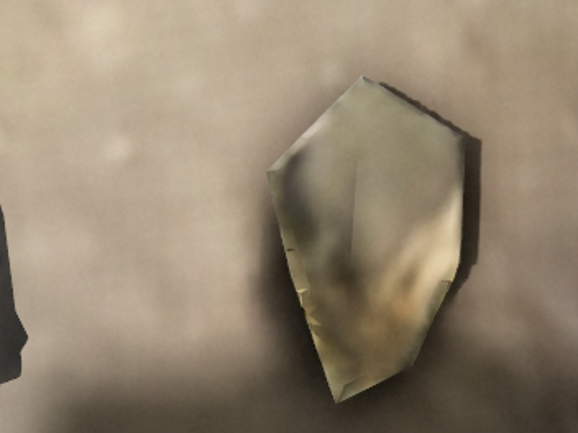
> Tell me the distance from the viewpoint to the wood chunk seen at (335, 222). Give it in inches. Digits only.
5
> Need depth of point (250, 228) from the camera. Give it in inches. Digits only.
5
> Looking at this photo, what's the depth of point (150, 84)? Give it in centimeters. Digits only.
13
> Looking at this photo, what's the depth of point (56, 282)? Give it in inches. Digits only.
5
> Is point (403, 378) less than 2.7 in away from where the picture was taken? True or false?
False.
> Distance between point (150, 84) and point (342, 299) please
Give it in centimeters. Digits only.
4
